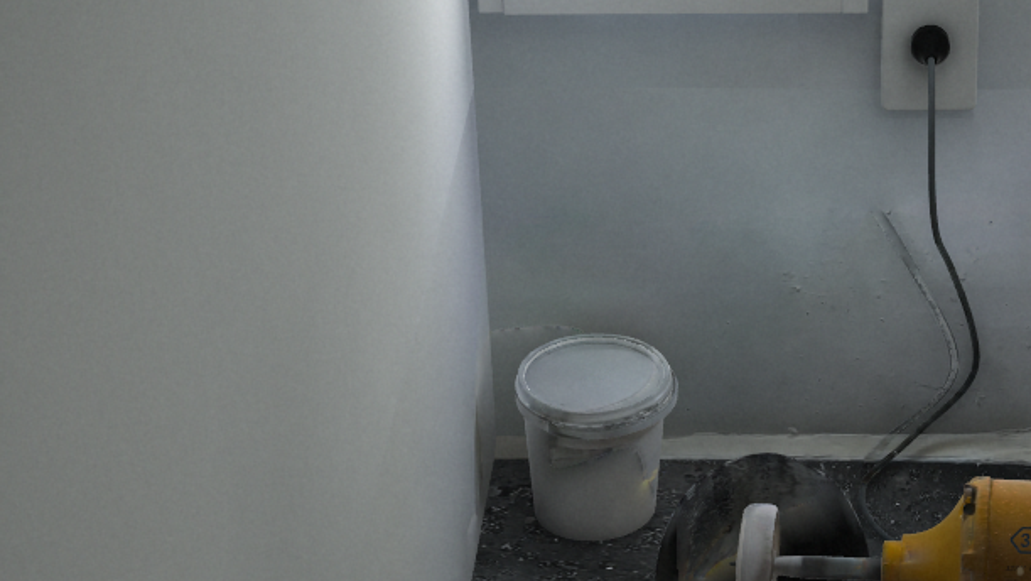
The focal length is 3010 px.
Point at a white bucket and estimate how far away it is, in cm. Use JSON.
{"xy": [621, 463], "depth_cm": 235.8}
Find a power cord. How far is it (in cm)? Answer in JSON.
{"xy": [927, 53], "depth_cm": 228.4}
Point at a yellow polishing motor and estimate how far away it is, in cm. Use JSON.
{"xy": [1013, 578], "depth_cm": 208.2}
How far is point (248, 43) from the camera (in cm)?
146.1
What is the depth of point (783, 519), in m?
2.27
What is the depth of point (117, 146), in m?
1.19
